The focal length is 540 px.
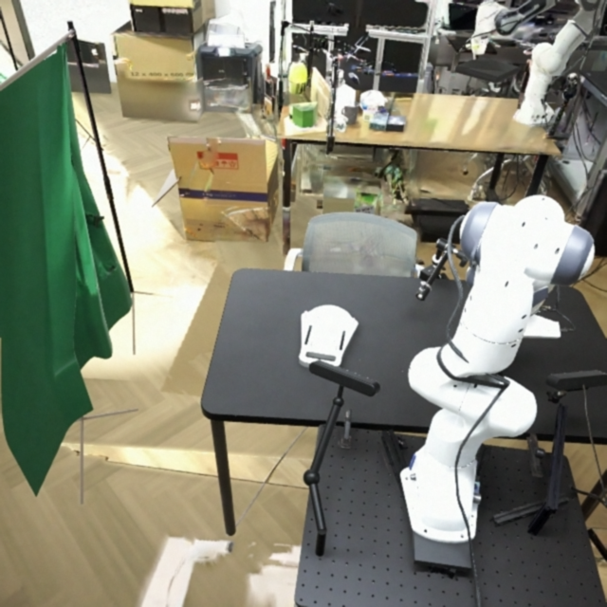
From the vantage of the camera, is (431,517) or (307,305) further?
(307,305)

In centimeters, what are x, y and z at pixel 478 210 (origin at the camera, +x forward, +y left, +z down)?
(93.4, -30.1, -16.1)

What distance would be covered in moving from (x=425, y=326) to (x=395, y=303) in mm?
145

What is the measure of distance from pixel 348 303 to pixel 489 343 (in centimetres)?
99.7

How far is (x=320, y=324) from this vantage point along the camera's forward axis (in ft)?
5.872

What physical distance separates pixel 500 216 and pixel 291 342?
956 mm

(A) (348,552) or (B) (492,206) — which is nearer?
(B) (492,206)

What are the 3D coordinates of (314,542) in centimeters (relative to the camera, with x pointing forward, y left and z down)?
(124.1, -2.5, 54.6)

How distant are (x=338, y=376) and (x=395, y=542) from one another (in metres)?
0.406

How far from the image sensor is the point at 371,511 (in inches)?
51.18

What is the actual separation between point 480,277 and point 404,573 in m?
0.697

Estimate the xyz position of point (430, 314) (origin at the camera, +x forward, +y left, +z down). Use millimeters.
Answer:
(1881, -439, 38)

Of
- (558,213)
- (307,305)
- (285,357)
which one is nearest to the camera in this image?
(558,213)

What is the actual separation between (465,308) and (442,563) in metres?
0.585

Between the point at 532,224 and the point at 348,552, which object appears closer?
the point at 532,224

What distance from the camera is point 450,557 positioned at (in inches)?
46.29

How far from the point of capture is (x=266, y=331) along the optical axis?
179.1 centimetres

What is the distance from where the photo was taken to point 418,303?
6.319ft

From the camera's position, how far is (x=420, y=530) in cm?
121.1

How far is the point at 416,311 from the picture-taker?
189.0 cm

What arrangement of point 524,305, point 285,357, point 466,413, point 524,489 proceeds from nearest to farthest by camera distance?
point 524,305, point 466,413, point 524,489, point 285,357

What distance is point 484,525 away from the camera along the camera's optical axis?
127.9 centimetres

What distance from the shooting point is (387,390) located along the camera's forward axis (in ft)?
5.288
